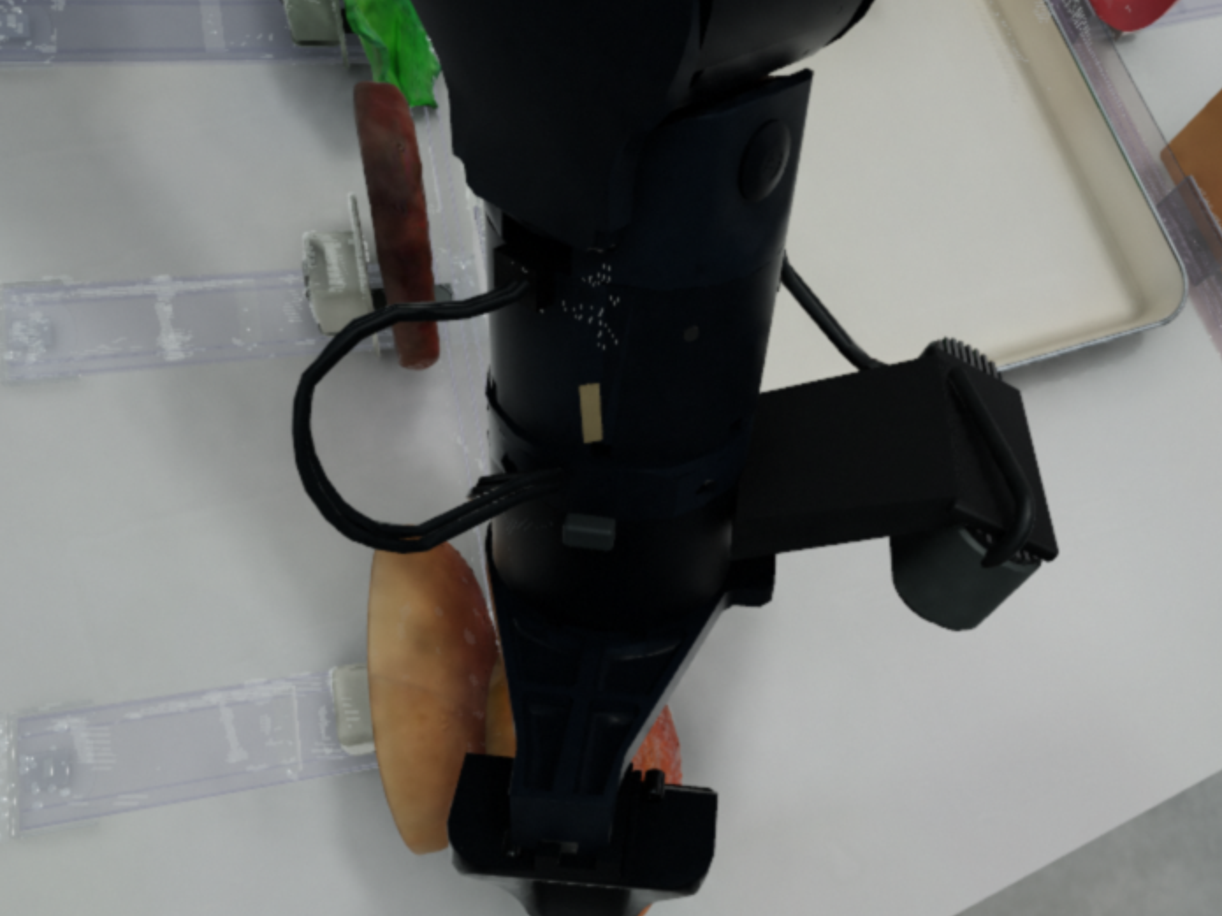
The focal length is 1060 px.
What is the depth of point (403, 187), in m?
0.30
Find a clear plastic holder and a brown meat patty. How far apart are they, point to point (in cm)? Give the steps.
Clear plastic holder: pixel (229, 737), depth ≈ 33.2 cm
Brown meat patty: pixel (396, 222), depth ≈ 30.3 cm
Offset in the image plane ≈ 16.6 cm
Depth offset = 33.2 − 30.3 = 2.9 cm
Distance = √(offset in the image plane² + depth offset²) = √(16.6² + 2.9²) = 16.9 cm
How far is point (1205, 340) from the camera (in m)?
0.49
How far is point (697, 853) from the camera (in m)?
0.22
